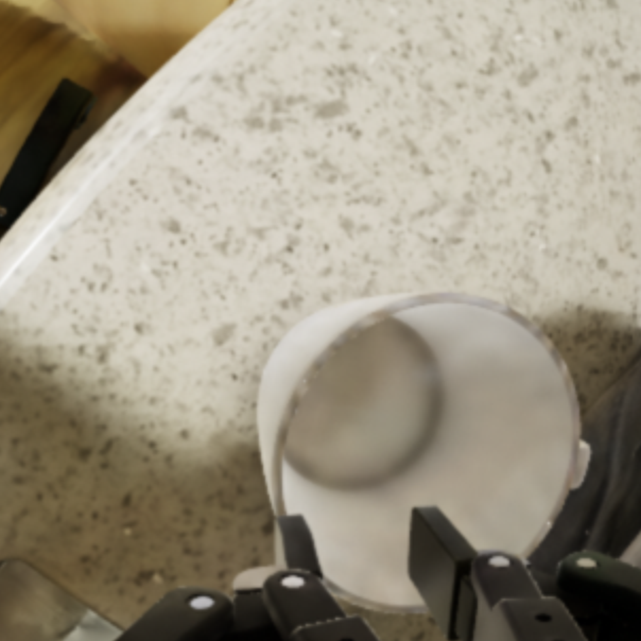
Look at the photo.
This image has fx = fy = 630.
extra depth of the surface at [565, 164] over the surface at [77, 166]: 0.054m
sensor-to-surface at [321, 389] distance: 0.271m
the surface at [349, 395] camera depth: 0.274m
the surface at [262, 359] camera distance: 0.273m
3D distance between the surface at [206, 565] and the surface at [565, 164]: 0.268m
the surface at [85, 236] depth value: 0.250m
the surface at [206, 565] depth estimate: 0.275m
real distance the surface at [262, 359] to the surface at [321, 389]: 0.029m
